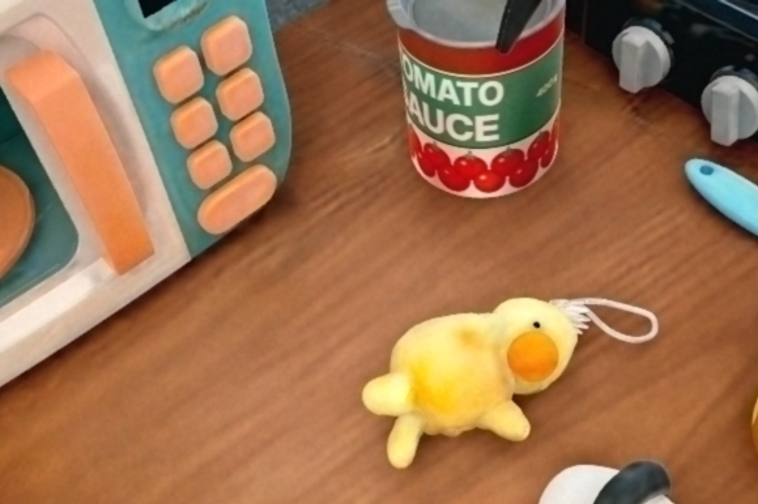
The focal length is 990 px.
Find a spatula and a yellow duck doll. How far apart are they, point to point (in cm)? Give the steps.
Spatula: pixel (740, 193), depth ≈ 39.2 cm
Yellow duck doll: pixel (515, 345), depth ≈ 33.5 cm
Gap in the image plane ≈ 11.4 cm
Depth gap = 39.2 − 33.5 = 5.7 cm
Total distance = √(gap in the image plane² + depth gap²) = √(11.4² + 5.7²) = 12.7 cm
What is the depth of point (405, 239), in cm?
41.4
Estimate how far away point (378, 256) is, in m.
0.410
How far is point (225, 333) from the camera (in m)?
0.397
